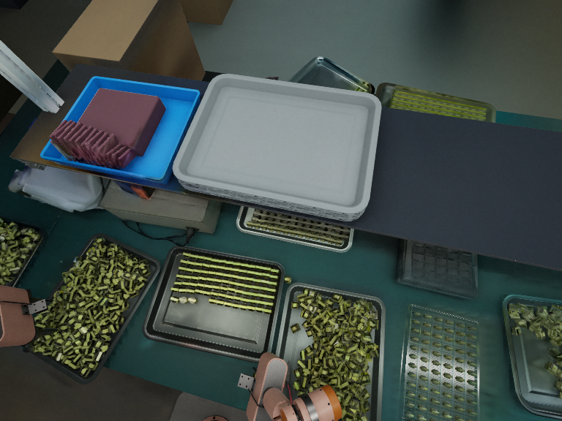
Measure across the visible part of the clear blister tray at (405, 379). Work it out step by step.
True size ≈ 20.7 cm
Opposite edges: (401, 361), (479, 361)
Apparent size = 479 - 401 = 78 px
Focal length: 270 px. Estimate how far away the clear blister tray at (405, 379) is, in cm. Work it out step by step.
Depth = focal length · true size / apparent size = 270 · 20.7 / 78 = 71.7 cm
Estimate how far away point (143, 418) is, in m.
1.358
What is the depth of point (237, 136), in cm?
58.7
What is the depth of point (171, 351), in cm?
81.1
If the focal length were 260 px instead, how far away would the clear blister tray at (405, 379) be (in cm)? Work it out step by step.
Depth = focal length · true size / apparent size = 260 · 20.7 / 78 = 69.0 cm
